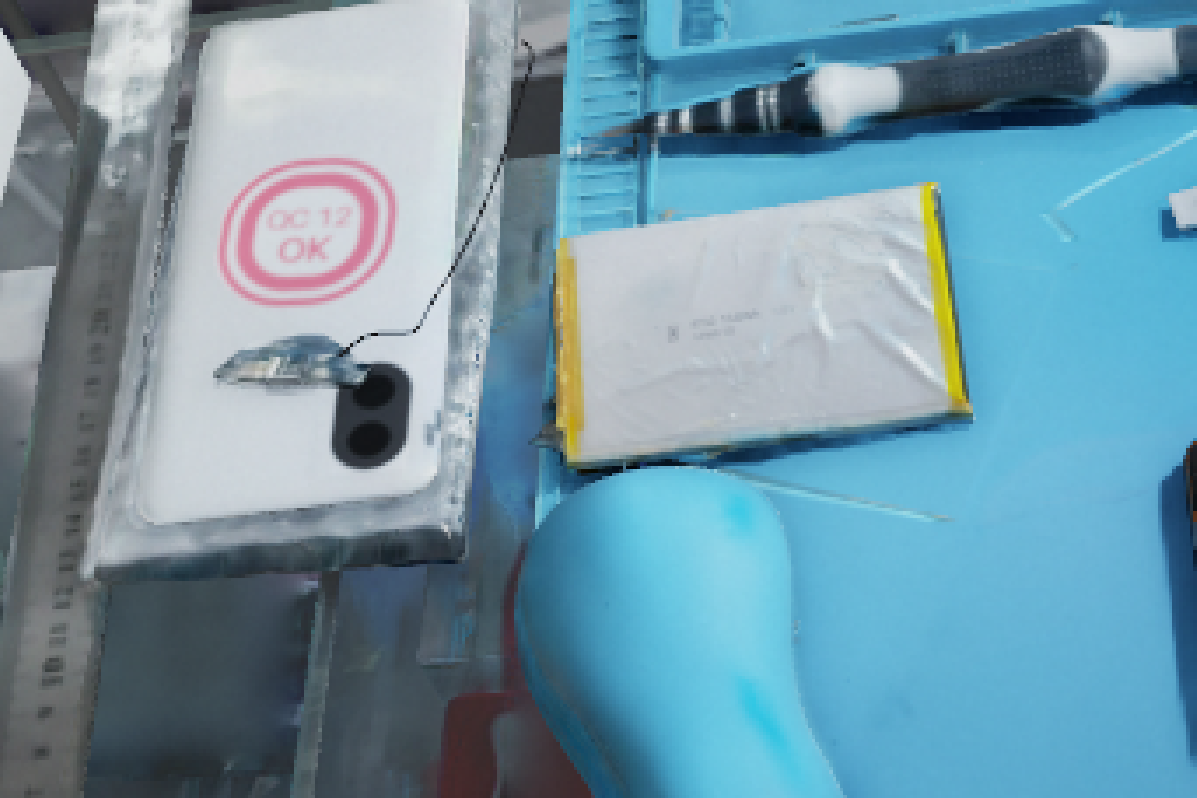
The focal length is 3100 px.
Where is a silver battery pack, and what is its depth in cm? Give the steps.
Pixel: (638, 348)
Edge pixels: (553, 360), (958, 301)
Span in the image = √((958 - 553)² + (360 - 301)²) = 409 px
True span ≈ 9.1 cm
Distance = focal length · true span / span in the image = 3100 · 9.1 / 409 = 69.0 cm
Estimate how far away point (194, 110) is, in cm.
79.6
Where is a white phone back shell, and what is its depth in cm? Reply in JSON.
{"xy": [320, 246], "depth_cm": 74.7}
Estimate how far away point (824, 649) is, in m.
0.643
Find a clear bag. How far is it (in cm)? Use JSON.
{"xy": [362, 533], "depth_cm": 69.3}
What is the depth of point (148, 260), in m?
0.778
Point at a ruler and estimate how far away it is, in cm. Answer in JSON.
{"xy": [33, 642], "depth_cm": 71.1}
